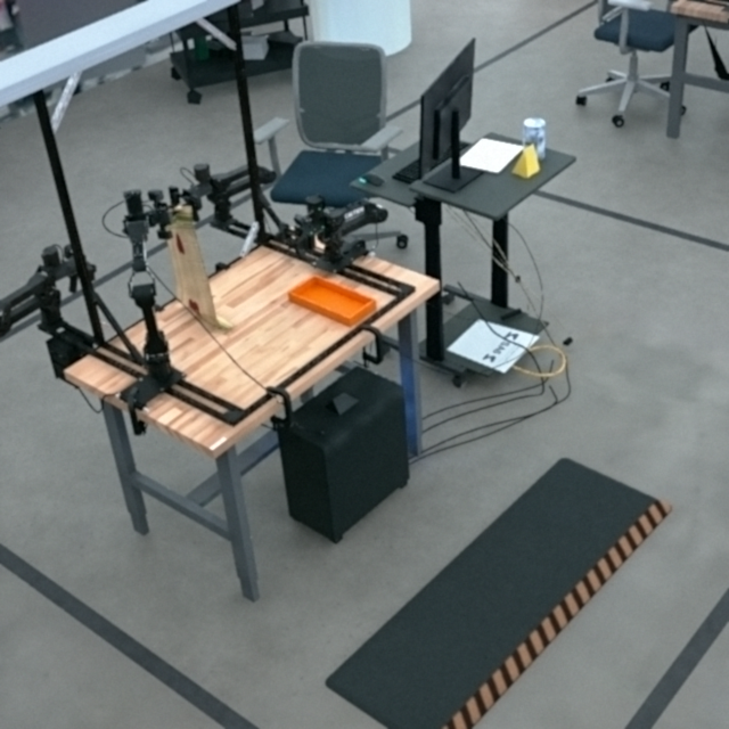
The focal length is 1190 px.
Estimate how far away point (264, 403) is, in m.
4.033
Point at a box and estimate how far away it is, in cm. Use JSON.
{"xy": [320, 299], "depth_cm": 453.6}
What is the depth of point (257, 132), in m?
5.854
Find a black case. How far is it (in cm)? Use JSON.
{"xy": [314, 489], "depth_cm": 452.0}
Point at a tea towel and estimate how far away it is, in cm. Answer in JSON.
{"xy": [185, 292], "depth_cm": 445.2}
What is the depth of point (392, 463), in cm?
474.2
